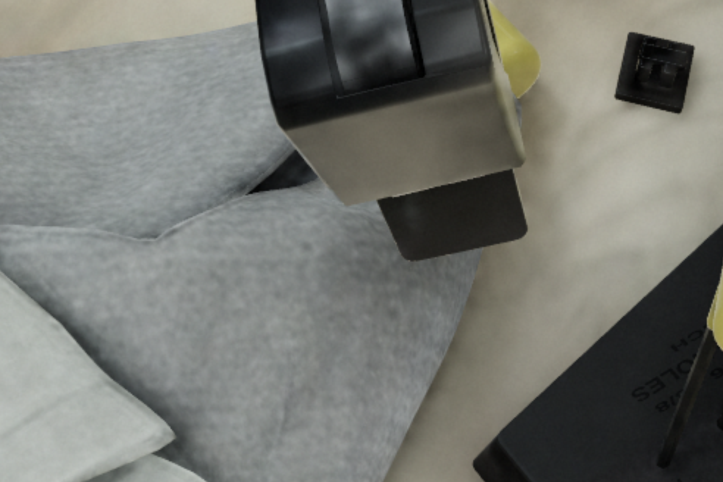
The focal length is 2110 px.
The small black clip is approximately 0.017 m in width.
